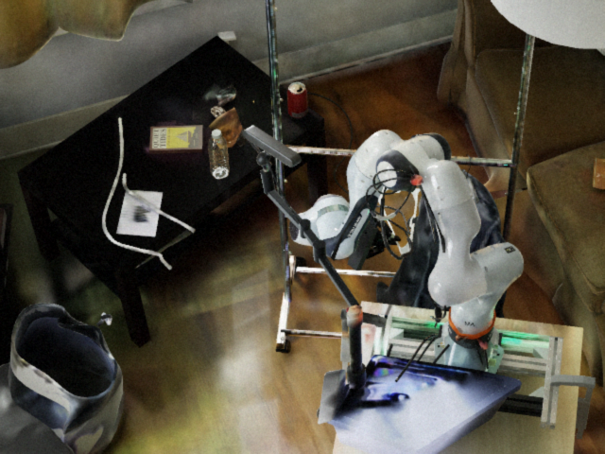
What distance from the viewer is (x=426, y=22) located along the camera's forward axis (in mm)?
5896

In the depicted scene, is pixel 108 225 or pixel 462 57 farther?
pixel 462 57

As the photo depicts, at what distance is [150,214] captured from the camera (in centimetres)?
495.2

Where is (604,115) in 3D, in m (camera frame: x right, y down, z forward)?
(1.013, -0.373, 5.152)

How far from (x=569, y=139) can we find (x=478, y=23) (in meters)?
0.56

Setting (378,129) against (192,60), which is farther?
(378,129)

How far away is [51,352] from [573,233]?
67.96 inches

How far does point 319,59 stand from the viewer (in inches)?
230.55

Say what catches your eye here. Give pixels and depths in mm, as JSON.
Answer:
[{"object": "red soda can", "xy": [297, 112], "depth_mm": 5169}, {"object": "white paper card", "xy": [135, 216], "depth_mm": 4949}, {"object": "metal clothes rack", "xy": [527, 48], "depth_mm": 4131}, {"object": "yellow book", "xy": [189, 136], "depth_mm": 5134}, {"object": "water bottle", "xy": [219, 150], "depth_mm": 4931}]

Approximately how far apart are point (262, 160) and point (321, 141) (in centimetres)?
132.9

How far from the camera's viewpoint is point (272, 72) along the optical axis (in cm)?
430.8

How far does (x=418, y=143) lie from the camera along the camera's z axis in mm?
3871

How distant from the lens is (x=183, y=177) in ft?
16.57

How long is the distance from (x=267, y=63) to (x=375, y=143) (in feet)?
6.29

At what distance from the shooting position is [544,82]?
526.0 centimetres

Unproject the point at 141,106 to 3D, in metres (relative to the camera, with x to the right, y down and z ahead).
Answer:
(-0.552, -0.413, 5.257)

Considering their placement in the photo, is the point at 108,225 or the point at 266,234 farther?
the point at 266,234

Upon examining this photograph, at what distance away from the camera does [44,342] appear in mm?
4967
